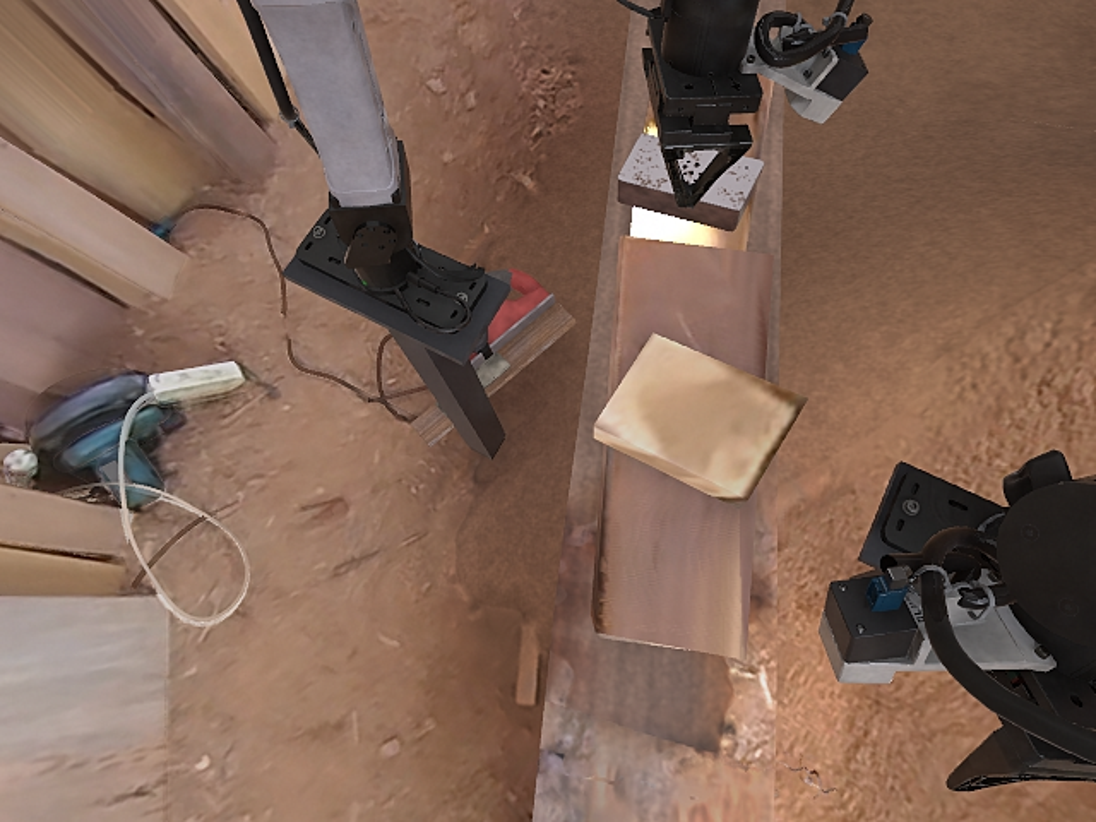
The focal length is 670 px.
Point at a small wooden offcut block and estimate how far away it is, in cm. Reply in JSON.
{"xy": [672, 434], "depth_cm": 54.1}
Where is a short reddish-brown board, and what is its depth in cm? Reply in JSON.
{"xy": [696, 589], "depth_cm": 53.2}
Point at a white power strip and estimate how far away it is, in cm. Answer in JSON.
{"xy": [204, 386], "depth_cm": 124.9}
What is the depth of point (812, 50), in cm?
42.9
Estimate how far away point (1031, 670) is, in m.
0.303
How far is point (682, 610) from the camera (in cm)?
52.7
